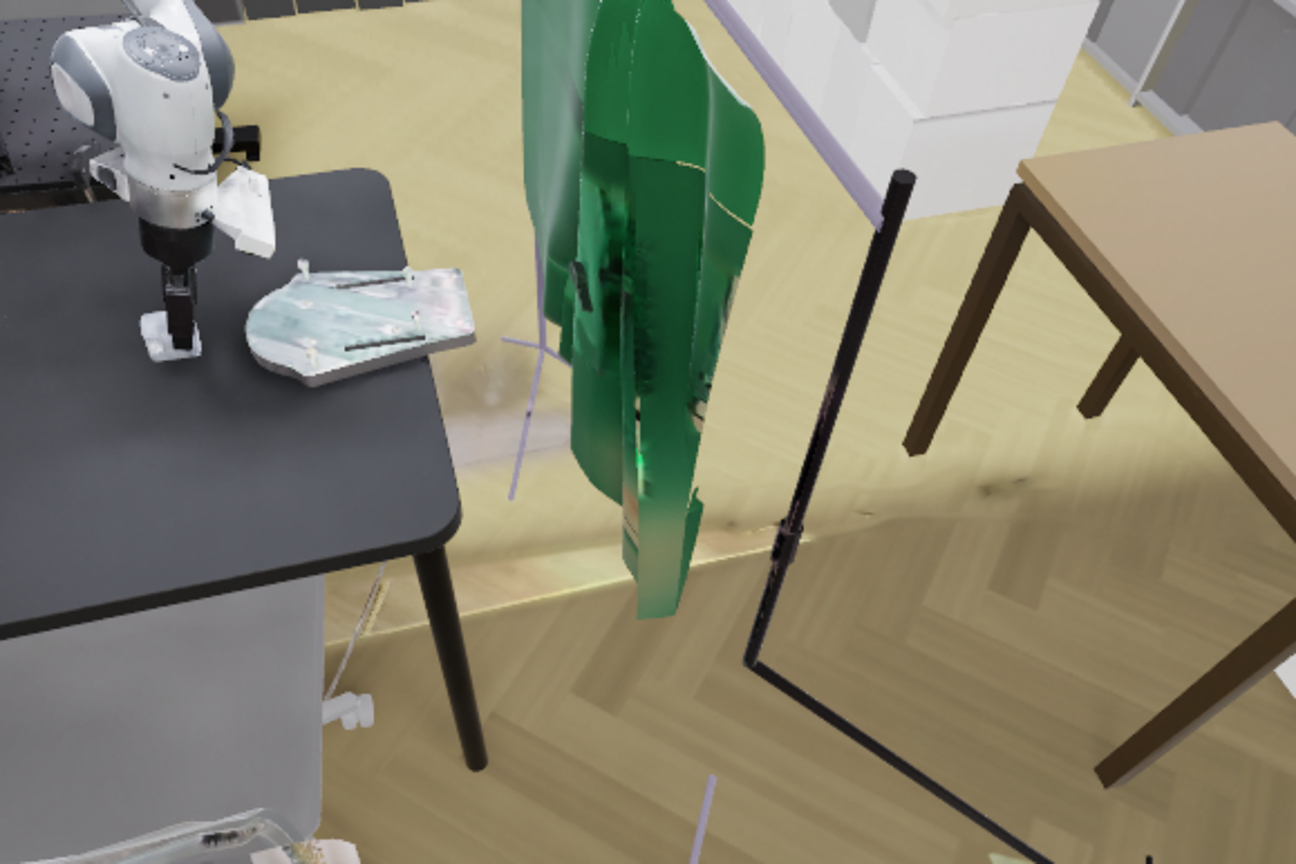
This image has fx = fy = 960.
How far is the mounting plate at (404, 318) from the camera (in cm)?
119.0
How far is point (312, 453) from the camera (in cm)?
110.5
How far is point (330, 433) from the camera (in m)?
1.12
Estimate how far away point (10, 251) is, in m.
1.29
